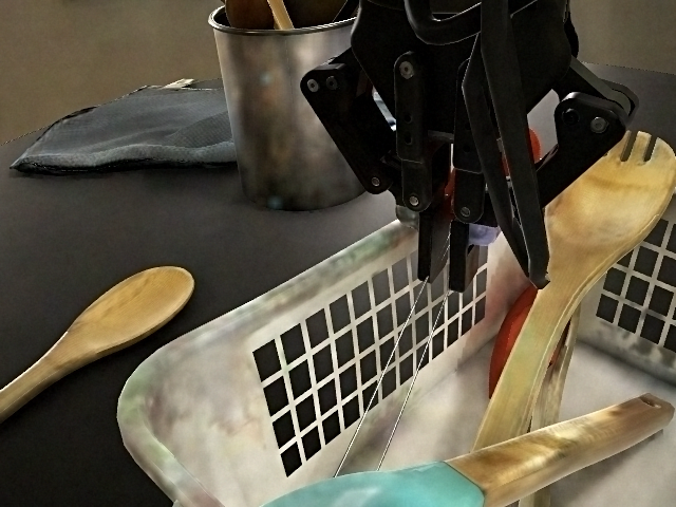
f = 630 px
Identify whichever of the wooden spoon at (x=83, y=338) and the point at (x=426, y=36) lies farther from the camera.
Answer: Of the wooden spoon at (x=83, y=338) and the point at (x=426, y=36), the one sitting further away is the wooden spoon at (x=83, y=338).
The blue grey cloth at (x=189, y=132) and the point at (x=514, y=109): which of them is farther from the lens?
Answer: Between the blue grey cloth at (x=189, y=132) and the point at (x=514, y=109), the more distant from the lens is the blue grey cloth at (x=189, y=132).
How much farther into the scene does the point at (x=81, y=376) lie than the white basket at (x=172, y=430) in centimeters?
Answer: Behind the white basket at (x=172, y=430), at a greater camera distance, sits the point at (x=81, y=376), by 16.7 centimetres.
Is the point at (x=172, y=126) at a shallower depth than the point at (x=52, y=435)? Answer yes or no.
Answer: No
